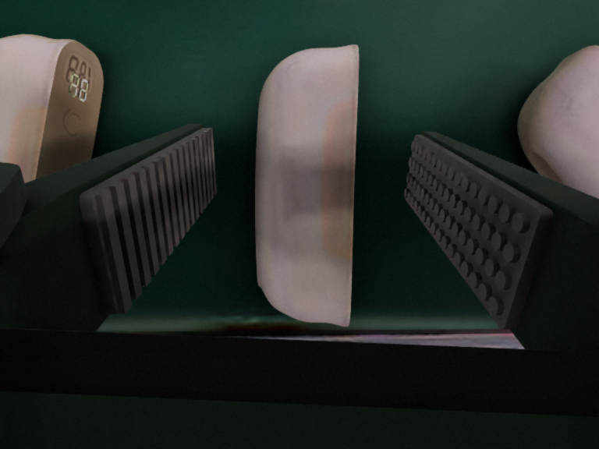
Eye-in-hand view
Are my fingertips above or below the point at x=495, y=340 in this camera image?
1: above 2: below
1
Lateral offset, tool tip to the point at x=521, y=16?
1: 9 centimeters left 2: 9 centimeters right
2
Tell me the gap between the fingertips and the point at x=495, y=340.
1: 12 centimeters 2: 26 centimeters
1
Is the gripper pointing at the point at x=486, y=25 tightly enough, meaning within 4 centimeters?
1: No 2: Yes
1
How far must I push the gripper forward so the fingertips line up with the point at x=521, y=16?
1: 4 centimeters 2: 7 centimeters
2
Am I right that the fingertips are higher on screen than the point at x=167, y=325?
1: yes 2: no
1
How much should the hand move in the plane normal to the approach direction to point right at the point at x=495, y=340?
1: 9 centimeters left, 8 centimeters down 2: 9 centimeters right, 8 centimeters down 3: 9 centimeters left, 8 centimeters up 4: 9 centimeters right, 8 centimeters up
2
